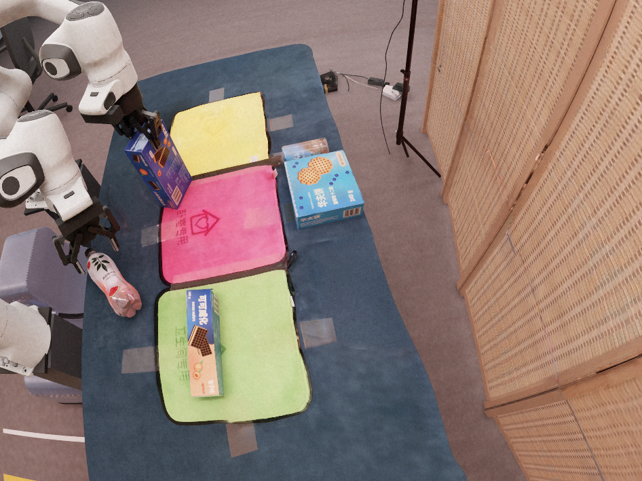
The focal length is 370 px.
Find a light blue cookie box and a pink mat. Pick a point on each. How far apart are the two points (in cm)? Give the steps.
Light blue cookie box: at (320, 203), depth ≈ 79.1 cm
Pink mat: at (210, 232), depth ≈ 81.3 cm
Gap in the image plane ≈ 26.5 cm
Depth gap = 81.3 - 79.1 = 2.2 cm
Straight-line distance = sqrt(gap in the image plane^2 + depth gap^2) = sqrt(26.5^2 + 2.2^2) = 26.6 cm
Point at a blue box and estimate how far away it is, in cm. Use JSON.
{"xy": [172, 190], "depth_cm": 81.5}
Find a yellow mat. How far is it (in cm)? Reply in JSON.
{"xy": [238, 117], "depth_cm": 103.0}
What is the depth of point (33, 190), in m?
0.46
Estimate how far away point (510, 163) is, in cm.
96.9
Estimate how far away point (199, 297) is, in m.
0.67
